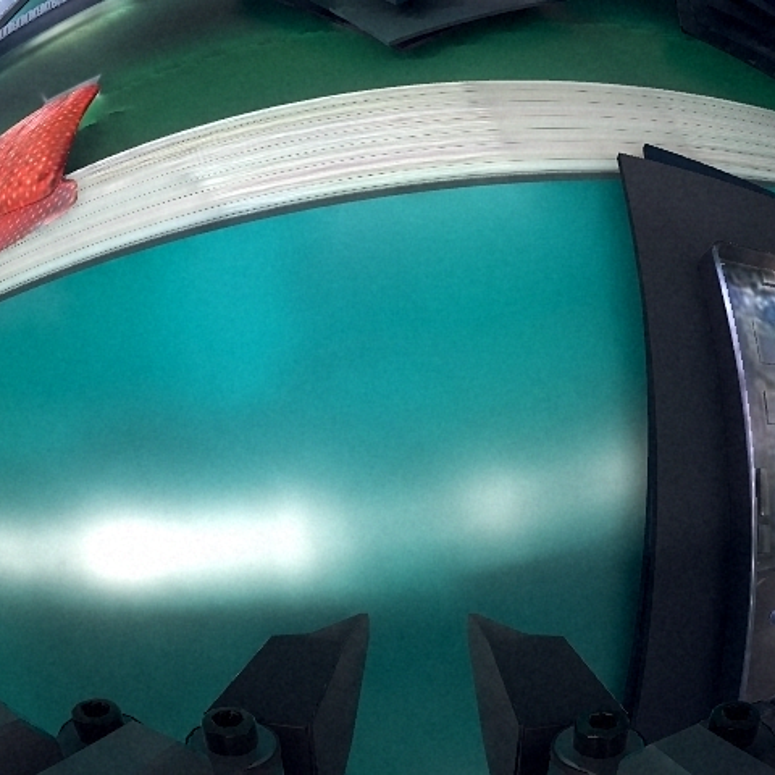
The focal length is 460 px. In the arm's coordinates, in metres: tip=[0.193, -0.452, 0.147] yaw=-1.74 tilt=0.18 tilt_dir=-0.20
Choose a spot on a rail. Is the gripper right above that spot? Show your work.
Rail: at (391, 149)
Where the gripper would land: (417, 587)
Offset right in the picture ≈ -0.013 m
Offset up in the picture ≈ 0.200 m
Picture right, in the arm's axes = (cos(yaw), sin(yaw)) = (cos(-1.74), sin(-1.74)) = (-0.168, -0.986)
Picture up, in the arm's axes = (-sin(yaw), cos(yaw)) = (0.986, -0.168)
Move = offset right · picture right + offset up · picture up = -0.013 · (-0.168, -0.986) + 0.200 · (0.986, -0.168) = (0.199, -0.021) m
Goal = tip + move = (0.193, -0.452) + (0.199, -0.021) = (0.392, -0.473) m
Distance to move = √(0.199² + (-0.021)²) = 0.200 m
Lined up (within 0.02 m)? 0.200 ≥ 0.02, so no
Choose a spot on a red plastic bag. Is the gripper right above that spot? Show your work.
Red plastic bag: at (15, 204)
Where the gripper would land: (417, 587)
Offset right in the picture ≈ -0.265 m
Offset up in the picture ≈ 0.200 m
Picture right, in the arm's axes = (cos(yaw), sin(yaw)) = (cos(-1.74), sin(-1.74)) = (-0.168, -0.986)
Picture up, in the arm's axes = (-sin(yaw), cos(yaw)) = (0.986, -0.168)
Move = offset right · picture right + offset up · picture up = -0.265 · (-0.168, -0.986) + 0.200 · (0.986, -0.168) = (0.242, 0.228) m
Goal = tip + move = (0.193, -0.452) + (0.242, 0.228) = (0.435, -0.224) m
Distance to move = √(0.242² + 0.228²) = 0.332 m
Lined up (within 0.02 m)? 0.332 ≥ 0.02, so no
